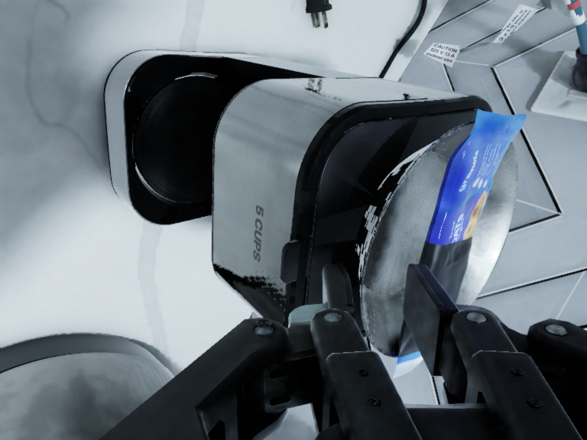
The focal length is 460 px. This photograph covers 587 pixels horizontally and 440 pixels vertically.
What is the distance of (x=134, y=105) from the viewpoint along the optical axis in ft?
1.150

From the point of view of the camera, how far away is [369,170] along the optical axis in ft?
0.742

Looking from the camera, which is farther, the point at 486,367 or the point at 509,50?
the point at 509,50

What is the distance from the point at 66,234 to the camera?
398mm

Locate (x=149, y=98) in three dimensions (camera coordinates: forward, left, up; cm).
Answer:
(36.0, 11.2, 9.4)

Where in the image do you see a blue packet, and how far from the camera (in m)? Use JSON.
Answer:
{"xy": [470, 181], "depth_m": 0.223}

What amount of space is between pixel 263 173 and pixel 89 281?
278mm

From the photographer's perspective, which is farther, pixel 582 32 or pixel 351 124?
pixel 582 32

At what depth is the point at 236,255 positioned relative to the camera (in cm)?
26.2

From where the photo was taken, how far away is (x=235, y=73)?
397 millimetres

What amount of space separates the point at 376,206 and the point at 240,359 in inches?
4.96

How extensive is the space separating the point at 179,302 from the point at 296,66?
284 millimetres

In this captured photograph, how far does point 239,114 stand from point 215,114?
167 mm

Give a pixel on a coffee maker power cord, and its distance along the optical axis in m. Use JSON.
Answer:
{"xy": [398, 47], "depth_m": 0.586}

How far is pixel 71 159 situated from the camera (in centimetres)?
37.9

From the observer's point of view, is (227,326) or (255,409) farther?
(227,326)

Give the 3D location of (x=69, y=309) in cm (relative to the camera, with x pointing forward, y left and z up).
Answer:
(42.5, 20.4, -8.2)

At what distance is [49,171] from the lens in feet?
1.219

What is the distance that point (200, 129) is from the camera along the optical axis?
399 millimetres
